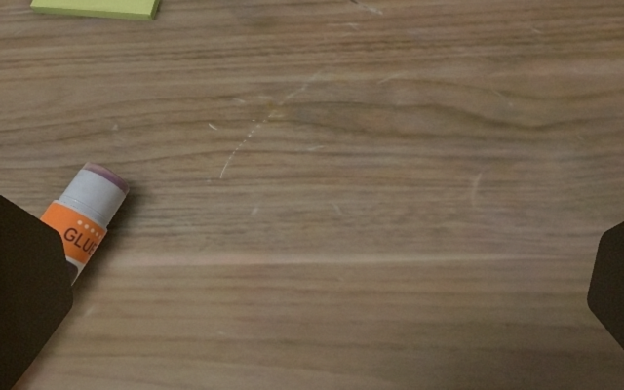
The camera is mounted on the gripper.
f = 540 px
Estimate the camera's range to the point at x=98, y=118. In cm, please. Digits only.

29.5

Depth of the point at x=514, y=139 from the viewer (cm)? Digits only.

28.1

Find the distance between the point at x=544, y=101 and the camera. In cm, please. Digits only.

29.1

